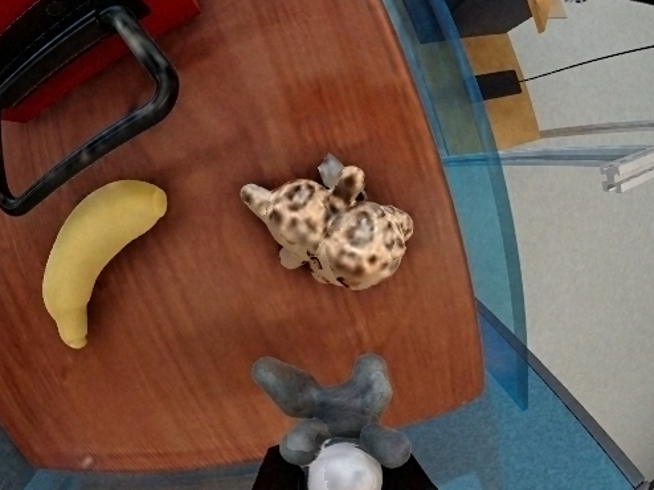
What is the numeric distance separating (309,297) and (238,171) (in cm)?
6.5

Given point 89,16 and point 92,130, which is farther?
point 92,130

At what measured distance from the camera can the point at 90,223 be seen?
0.356 feet

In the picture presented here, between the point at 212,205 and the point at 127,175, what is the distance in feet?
0.15

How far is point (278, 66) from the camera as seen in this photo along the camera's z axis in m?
0.13

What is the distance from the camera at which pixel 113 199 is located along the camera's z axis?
11.1cm

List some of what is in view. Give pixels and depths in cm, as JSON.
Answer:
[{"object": "spotted leopard plush", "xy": [367, 233], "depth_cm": 11.5}, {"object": "yellow banana", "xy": [94, 241], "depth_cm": 11.1}, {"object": "grey plush toy", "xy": [346, 460], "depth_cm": 8.0}]

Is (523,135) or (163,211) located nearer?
(163,211)

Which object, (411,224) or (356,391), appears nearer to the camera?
(356,391)

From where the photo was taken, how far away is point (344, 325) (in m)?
0.16

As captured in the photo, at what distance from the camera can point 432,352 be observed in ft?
0.53

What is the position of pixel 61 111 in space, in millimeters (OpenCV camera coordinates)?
(-138, -69, 124)

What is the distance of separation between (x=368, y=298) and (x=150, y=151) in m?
0.12

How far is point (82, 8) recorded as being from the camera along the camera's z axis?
7.2cm

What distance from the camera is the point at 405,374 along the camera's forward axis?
0.16m

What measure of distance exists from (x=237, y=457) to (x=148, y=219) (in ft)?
0.50

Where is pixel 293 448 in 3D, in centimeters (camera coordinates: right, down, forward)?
(-1.0, 6.0, 8.5)

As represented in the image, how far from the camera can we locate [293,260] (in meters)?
0.14
